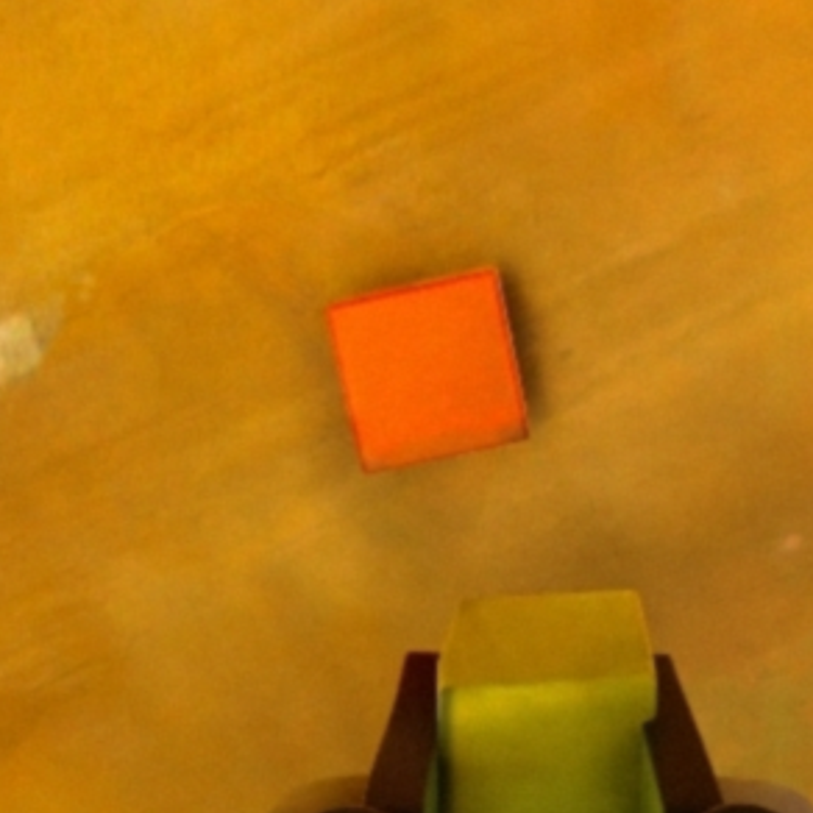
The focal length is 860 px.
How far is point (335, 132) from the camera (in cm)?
20.3
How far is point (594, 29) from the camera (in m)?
0.201
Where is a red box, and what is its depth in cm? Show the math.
Location: (441, 329)
Edges: (409, 281), (447, 456)
Size in pixels = √((447 - 409)² + (456 - 281)²) = 179 px
Real size ≈ 3.8 cm
Distance = focal length · real size / size in pixels = 860 · 3.8 / 179 = 18.3 cm
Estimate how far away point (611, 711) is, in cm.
11.2
